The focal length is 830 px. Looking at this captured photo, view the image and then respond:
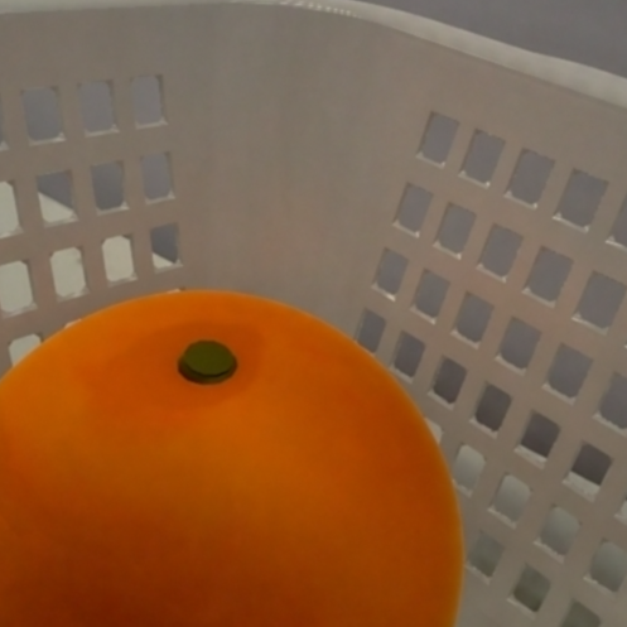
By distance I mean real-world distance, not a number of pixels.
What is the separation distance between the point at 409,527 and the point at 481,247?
0.220 ft

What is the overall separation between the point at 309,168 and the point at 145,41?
0.042 metres

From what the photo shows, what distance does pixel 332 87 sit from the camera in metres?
0.171

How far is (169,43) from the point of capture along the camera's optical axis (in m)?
0.156

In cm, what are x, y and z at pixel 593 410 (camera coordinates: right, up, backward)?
(4.9, -1.7, -14.3)

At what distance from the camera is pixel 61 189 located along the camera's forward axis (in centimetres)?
35.6

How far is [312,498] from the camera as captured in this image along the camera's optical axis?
97 mm

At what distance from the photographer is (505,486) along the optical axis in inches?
8.33

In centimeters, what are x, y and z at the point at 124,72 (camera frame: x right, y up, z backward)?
(-3.4, 4.4, -15.2)

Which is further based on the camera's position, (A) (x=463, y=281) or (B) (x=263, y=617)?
(A) (x=463, y=281)

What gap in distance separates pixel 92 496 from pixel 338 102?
4.11 inches

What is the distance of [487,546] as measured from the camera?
193 millimetres

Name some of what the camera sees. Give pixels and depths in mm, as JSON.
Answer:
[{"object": "white plastic basket", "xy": [268, 110], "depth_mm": 172}, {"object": "orange", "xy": [107, 506], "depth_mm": 93}]

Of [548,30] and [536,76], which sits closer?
[536,76]

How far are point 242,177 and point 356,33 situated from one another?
3.7 cm

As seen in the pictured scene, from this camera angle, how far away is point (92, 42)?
14.6 cm

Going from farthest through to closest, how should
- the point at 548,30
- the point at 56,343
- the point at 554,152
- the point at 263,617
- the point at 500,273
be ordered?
the point at 500,273, the point at 548,30, the point at 554,152, the point at 56,343, the point at 263,617

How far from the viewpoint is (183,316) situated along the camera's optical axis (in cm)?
11.4
